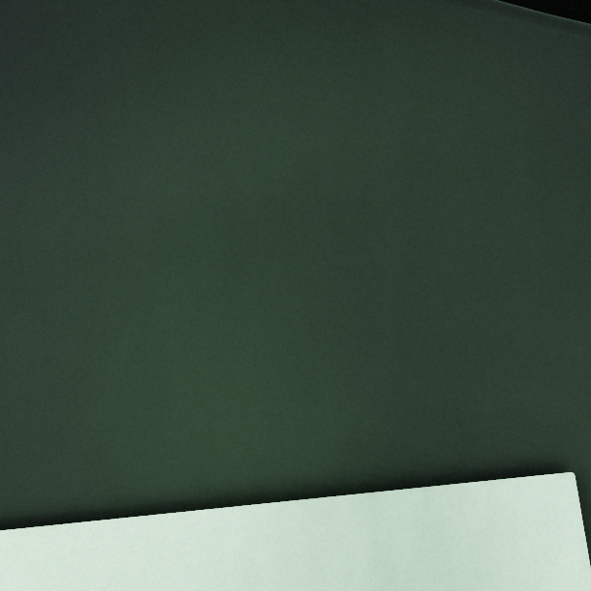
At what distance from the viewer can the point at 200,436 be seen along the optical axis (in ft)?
0.741

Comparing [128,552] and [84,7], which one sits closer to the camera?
[128,552]

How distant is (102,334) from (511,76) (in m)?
0.111

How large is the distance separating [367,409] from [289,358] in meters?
0.020

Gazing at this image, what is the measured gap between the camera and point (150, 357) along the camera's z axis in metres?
0.231

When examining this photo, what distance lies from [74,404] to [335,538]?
0.207ft

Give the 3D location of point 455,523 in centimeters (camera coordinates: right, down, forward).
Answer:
(3.3, 4.7, 21.4)

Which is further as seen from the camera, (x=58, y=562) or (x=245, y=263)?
(x=245, y=263)

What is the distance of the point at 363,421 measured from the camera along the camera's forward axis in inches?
8.92

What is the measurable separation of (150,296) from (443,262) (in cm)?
6.6

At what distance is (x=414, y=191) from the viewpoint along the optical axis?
238 mm

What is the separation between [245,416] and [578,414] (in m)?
0.072

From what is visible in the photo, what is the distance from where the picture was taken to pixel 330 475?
0.223 m

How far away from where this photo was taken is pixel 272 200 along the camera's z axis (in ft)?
0.785

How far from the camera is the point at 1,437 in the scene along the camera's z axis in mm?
226

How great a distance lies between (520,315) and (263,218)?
6.2cm

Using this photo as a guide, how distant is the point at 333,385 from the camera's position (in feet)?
0.751

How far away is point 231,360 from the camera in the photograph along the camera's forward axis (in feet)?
0.756

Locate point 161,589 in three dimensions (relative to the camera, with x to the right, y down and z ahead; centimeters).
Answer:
(-2.7, 5.9, 21.0)

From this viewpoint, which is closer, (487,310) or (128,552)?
(128,552)

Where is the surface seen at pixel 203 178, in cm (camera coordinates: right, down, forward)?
(-2.1, -2.7, 24.0)
